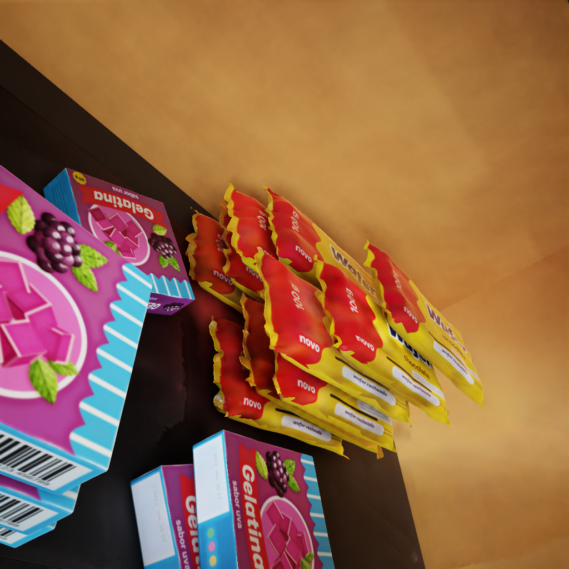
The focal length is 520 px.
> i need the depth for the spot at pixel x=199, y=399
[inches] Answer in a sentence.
The depth is 14.6 inches.
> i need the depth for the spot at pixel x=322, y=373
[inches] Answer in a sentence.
The depth is 14.5 inches.
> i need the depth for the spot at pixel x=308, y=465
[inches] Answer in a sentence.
The depth is 13.5 inches.
